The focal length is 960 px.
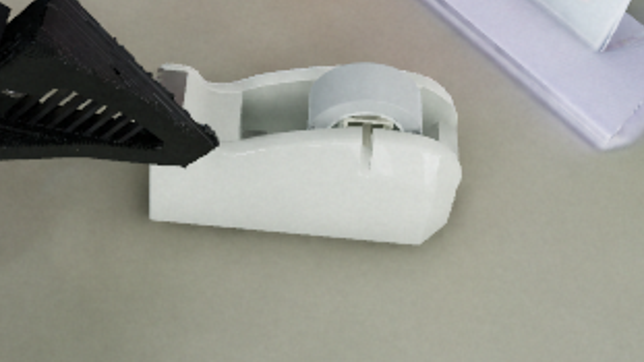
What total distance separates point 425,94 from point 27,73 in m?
0.17

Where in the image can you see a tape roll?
(346,79)

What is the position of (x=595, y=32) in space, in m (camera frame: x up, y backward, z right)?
(0.071, -0.445, 0.131)

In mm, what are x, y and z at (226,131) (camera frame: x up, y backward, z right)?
(19, -366, -35)

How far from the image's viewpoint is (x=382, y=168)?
0.35 meters

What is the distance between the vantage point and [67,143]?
289 millimetres

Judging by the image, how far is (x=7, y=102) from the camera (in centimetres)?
27.1

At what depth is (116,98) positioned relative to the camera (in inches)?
10.57

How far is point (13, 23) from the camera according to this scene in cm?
25.6

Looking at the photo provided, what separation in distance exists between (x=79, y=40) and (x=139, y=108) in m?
0.03

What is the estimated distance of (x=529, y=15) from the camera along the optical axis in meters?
0.46

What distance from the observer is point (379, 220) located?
0.38 metres

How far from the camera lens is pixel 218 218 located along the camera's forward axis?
38.1cm
